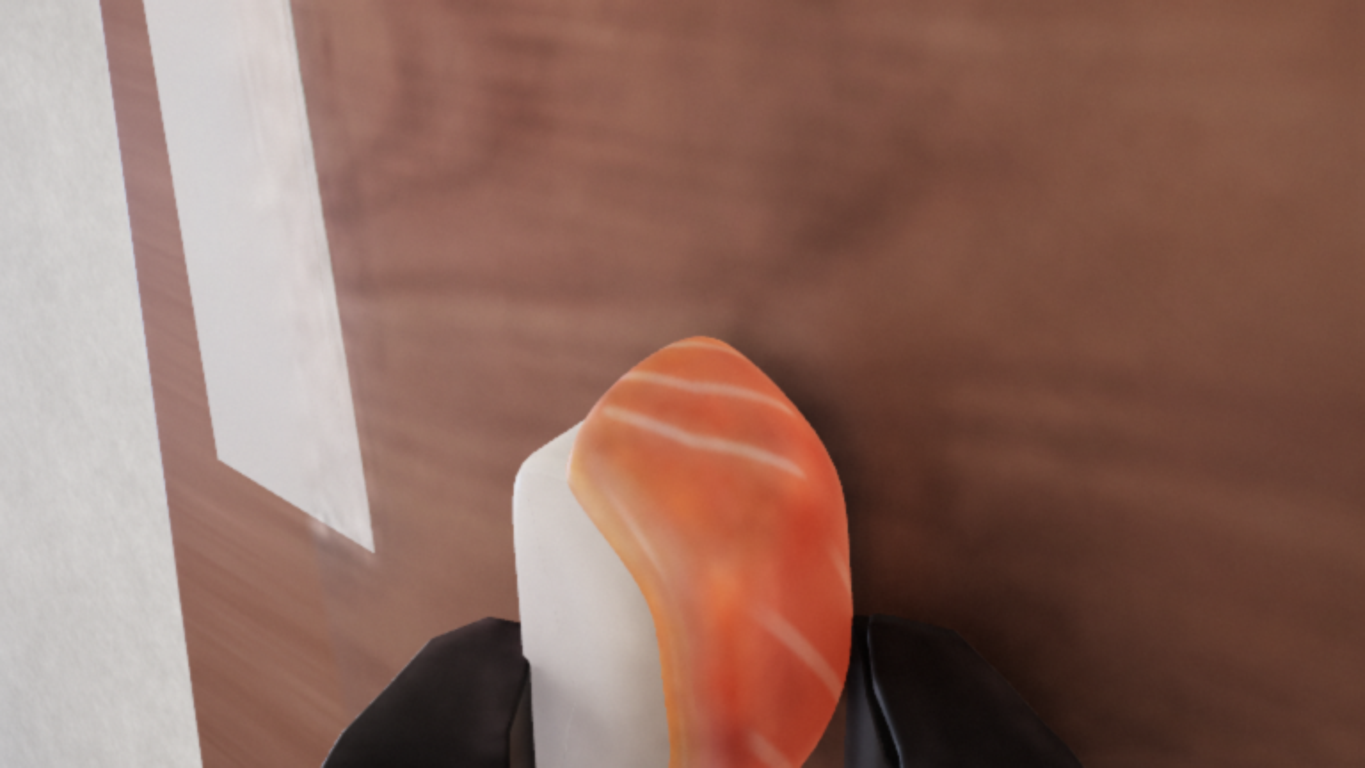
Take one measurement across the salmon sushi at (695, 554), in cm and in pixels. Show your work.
Actual size ≈ 3.3 cm
Endpoints: (515, 565), (849, 545)
Apparent size = √((849 - 515)² + (565 - 545)²) = 335 px
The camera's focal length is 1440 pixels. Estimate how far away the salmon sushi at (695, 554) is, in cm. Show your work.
Distance = focal length · actual size / apparent size = 1440 · 3.3 / 335 = 14.2 cm
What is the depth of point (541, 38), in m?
0.169
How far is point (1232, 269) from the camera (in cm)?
12.3
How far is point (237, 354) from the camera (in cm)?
23.5
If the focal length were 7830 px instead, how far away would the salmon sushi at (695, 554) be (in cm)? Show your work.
Distance = focal length · actual size / apparent size = 7830 · 3.3 / 335 = 77.1 cm
